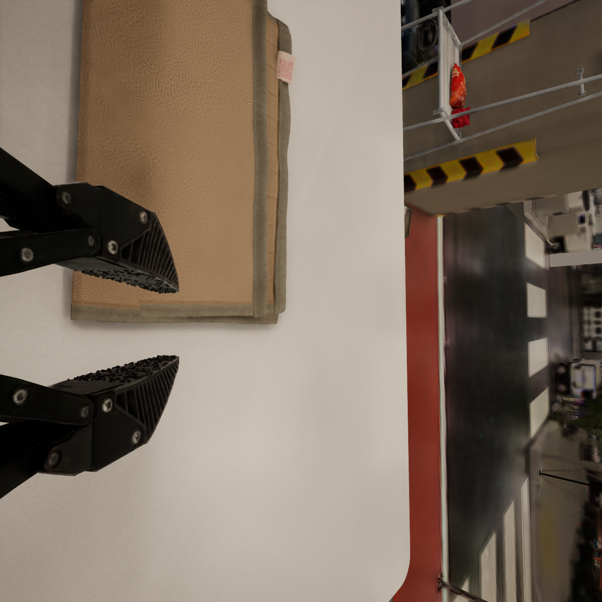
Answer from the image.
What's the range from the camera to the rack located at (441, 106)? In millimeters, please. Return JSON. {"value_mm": 1782}
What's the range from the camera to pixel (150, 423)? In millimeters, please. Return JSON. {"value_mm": 158}
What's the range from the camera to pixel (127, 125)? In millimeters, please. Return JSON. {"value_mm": 286}
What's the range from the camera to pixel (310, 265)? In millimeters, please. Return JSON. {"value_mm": 469}
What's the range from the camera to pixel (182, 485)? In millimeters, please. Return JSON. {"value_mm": 328}
